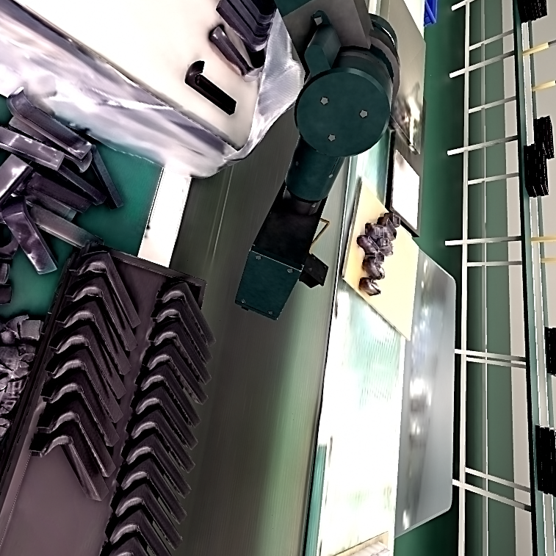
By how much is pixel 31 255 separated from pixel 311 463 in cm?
74.3

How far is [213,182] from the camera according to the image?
2.129 ft

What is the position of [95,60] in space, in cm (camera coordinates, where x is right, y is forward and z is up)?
(-22.8, 40.2, 27.2)

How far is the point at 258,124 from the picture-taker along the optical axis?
586mm

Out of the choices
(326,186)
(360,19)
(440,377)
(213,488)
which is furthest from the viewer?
(440,377)

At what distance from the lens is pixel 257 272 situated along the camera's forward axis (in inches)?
11.64

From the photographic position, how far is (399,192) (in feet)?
4.076

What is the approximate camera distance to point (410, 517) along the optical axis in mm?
1681

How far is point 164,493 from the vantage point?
42.3 cm

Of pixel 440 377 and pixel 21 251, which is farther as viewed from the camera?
pixel 440 377

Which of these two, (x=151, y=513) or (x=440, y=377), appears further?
(x=440, y=377)

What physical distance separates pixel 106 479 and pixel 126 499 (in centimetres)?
3.1

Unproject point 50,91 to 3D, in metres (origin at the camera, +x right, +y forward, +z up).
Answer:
(-0.289, 0.409, 0.238)

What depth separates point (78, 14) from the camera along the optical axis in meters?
0.371

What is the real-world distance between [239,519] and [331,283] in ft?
1.772

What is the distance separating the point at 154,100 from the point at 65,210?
0.190 metres

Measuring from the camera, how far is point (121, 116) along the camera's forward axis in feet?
1.514

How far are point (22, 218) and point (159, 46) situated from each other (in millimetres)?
292

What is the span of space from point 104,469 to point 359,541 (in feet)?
2.936

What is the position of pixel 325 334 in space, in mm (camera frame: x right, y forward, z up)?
(112, 928, -132)

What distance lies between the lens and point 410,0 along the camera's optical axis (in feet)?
4.808

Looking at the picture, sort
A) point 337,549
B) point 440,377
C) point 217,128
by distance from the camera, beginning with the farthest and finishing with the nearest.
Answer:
point 440,377 > point 337,549 > point 217,128

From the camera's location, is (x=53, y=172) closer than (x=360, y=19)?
No
